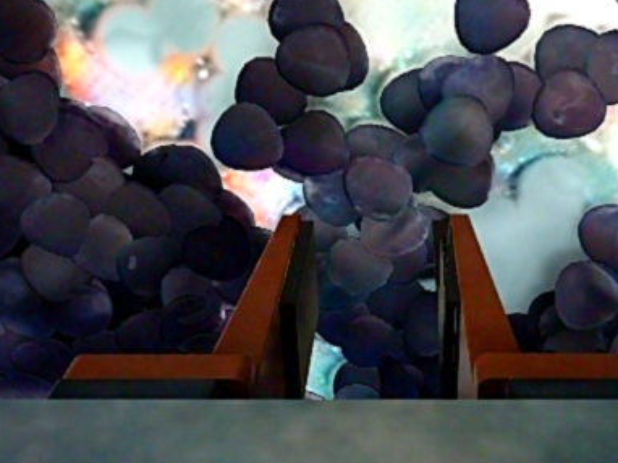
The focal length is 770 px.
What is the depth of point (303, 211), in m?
0.224
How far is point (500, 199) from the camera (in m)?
0.224
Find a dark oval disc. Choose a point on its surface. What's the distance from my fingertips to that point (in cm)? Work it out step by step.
Where the fingertips would meet: at (375, 267), depth ≈ 17.9 cm
Dark oval disc: at (68, 204), depth ≈ 20.9 cm
Ahead = object depth − fingertip depth = 20.9 − 17.9 = 3.0 cm
Right of the fingertips ≈ -8.4 cm
Down from the fingertips ≈ -1.5 cm
Straight-line distance = √(ahead² + right² + down²) = √(3.0² + (-8.4)² + (-1.5)²) = 9.0 cm
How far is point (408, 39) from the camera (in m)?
0.204
